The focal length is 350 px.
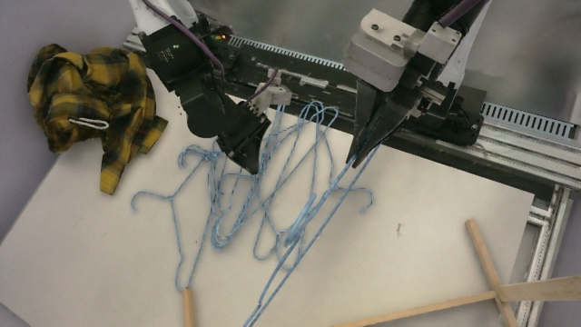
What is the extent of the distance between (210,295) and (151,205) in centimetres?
26.9

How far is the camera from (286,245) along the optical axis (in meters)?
0.261

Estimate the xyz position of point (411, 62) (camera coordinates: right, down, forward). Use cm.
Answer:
(8.3, -6.9, 24.0)

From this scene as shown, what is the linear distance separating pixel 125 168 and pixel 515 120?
0.930 metres

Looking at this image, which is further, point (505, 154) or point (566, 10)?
point (566, 10)

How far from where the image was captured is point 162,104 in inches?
38.12

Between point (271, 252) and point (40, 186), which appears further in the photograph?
point (40, 186)

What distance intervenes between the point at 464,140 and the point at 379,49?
57.0 cm

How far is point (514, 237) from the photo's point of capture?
66.8 centimetres

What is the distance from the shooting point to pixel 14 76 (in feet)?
2.819

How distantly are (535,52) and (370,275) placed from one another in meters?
0.618

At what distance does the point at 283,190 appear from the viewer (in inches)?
31.57

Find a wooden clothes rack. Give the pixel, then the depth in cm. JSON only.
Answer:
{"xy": [556, 292], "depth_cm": 41.9}

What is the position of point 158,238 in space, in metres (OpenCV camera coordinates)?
(-0.310, 0.176, 0.824)

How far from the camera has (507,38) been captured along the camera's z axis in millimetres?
814

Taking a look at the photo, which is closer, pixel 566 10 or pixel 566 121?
pixel 566 121

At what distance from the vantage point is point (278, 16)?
98.8cm

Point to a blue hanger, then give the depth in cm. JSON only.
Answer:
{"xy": [287, 242], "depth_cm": 25.7}

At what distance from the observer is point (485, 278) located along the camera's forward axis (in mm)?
654
